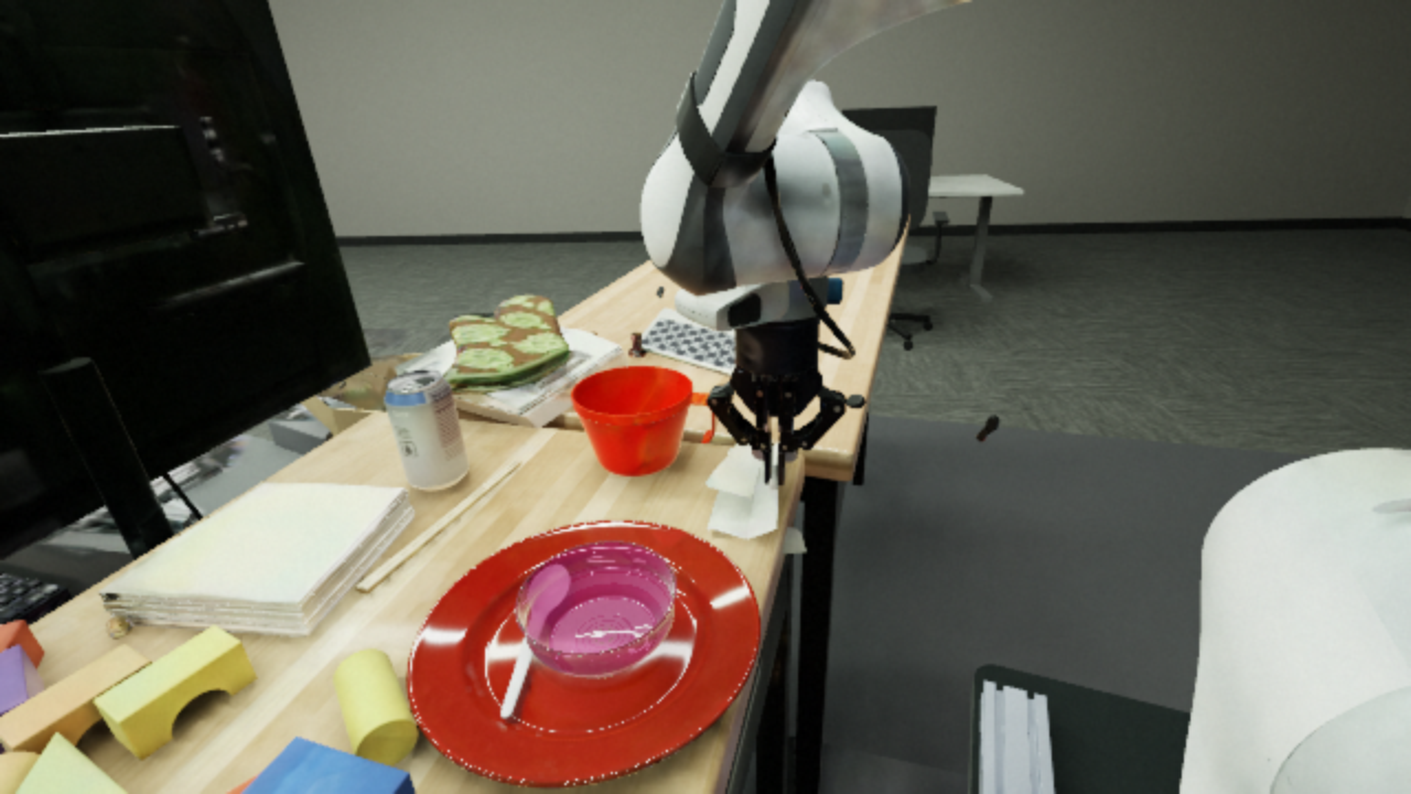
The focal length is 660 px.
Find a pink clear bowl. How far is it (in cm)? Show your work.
Pixel: (576, 634)
Edges: (515, 609), (674, 609)
Size in pixels = 674 - 515 = 159 px
Real size: about 11.8 cm
Distance from the camera = focal length * real size / size in pixels = 660 * 11.8 / 159 = 49.0 cm
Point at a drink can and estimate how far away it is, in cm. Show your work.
Pixel: (426, 464)
Edges: (410, 370), (444, 489)
Size in pixels = sqrt((444 - 410)^2 + (489 - 370)^2) = 124 px
Real size: about 13.2 cm
Distance from the camera = focal length * real size / size in pixels = 660 * 13.2 / 124 = 70.3 cm
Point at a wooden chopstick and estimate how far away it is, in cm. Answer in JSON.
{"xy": [464, 508], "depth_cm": 66.9}
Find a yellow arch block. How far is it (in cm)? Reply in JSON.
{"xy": [221, 658], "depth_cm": 46.1}
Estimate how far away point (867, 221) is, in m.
0.42
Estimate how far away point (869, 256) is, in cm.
44.0
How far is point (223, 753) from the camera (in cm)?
43.2
